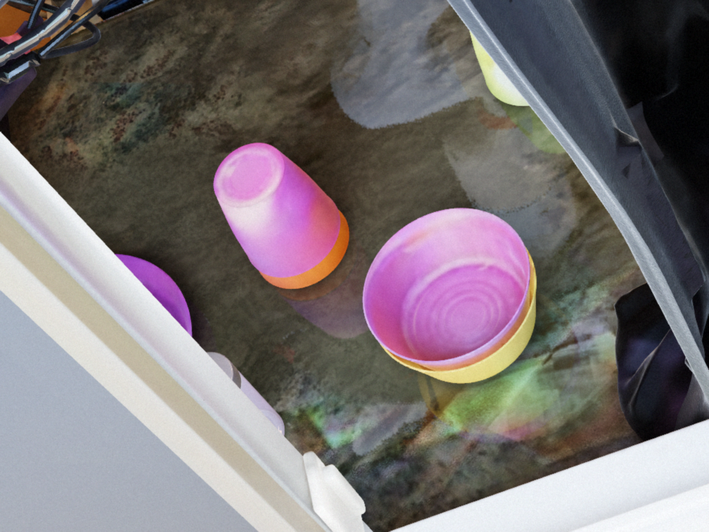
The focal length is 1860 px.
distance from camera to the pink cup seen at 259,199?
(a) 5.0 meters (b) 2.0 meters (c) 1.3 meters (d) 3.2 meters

(c) 1.3 meters

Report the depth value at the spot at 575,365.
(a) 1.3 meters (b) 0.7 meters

(a) 1.3 meters

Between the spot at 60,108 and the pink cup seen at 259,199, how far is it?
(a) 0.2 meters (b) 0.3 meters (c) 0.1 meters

(b) 0.3 meters

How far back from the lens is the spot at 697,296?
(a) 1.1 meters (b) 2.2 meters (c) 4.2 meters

(a) 1.1 meters

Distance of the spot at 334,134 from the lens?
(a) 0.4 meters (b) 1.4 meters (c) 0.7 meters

(b) 1.4 meters

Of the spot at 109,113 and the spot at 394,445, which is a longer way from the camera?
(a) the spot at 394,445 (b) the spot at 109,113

(b) the spot at 109,113

